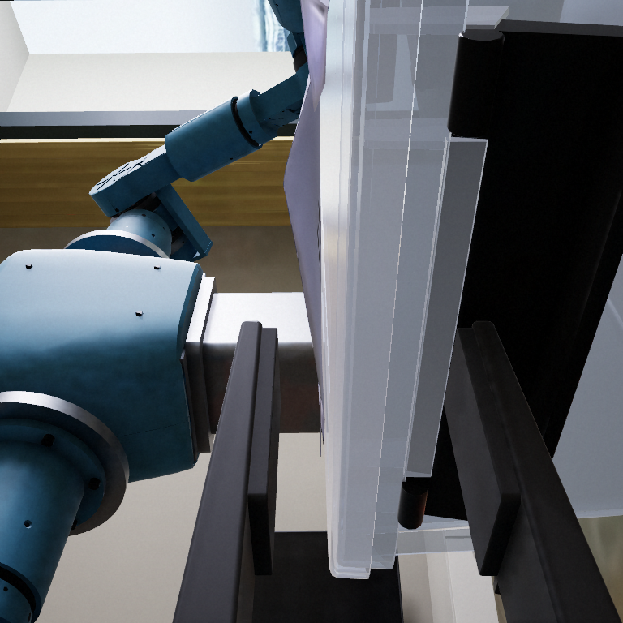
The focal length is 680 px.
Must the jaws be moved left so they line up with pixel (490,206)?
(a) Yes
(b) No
b
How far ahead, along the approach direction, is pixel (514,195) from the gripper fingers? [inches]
0.3 inches
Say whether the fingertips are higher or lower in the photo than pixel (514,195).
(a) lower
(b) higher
a
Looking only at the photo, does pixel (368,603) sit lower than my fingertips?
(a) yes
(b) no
a
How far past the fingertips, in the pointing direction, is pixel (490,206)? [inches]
0.3 inches
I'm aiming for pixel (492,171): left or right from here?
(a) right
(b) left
a
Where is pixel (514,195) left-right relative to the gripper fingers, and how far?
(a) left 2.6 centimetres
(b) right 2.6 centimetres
b
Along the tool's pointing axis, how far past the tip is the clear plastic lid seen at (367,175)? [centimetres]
0.6 centimetres
